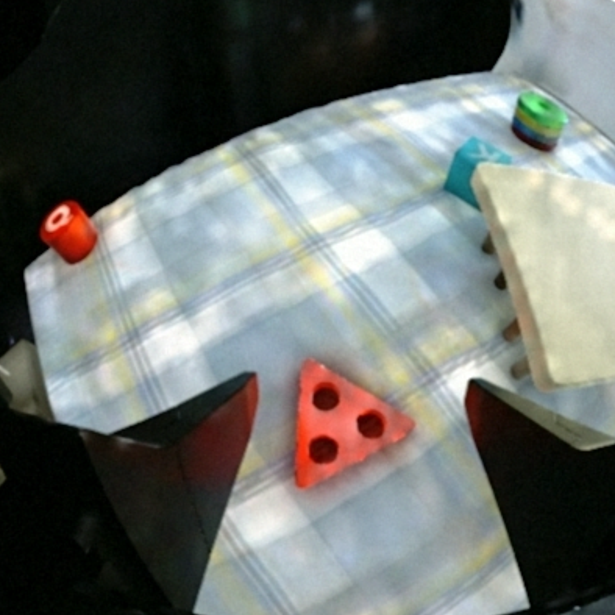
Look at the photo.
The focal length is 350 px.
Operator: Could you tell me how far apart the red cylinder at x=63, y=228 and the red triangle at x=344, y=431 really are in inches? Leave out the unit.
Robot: 7.5
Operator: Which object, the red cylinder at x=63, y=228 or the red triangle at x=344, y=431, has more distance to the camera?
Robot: red cylinder
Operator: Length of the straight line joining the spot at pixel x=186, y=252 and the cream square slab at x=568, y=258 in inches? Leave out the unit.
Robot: 7.4
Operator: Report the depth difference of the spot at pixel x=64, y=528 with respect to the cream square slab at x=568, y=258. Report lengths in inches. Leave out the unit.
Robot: -3.1
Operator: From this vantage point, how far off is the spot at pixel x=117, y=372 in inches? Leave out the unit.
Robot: 6.1
